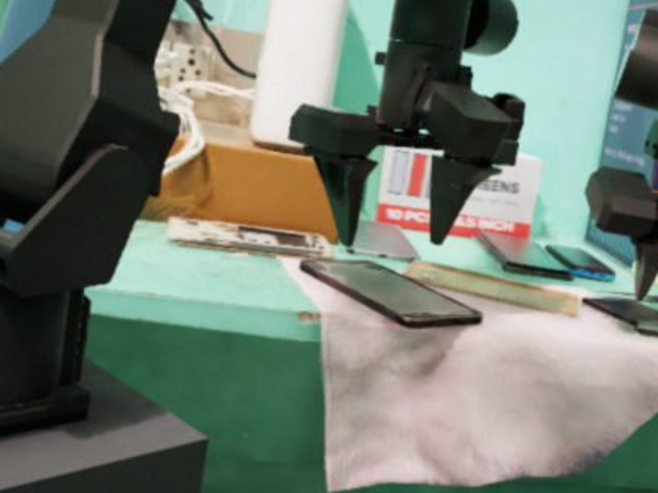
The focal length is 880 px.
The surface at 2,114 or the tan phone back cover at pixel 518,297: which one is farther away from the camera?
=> tan phone back cover at pixel 518,297
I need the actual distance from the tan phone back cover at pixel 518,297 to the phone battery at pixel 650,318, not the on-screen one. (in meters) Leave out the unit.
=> 0.114
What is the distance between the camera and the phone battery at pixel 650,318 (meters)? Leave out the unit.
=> 0.736
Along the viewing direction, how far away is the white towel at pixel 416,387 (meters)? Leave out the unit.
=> 0.646
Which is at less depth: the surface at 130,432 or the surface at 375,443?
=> surface at 130,432
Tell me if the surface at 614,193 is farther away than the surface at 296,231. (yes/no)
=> no
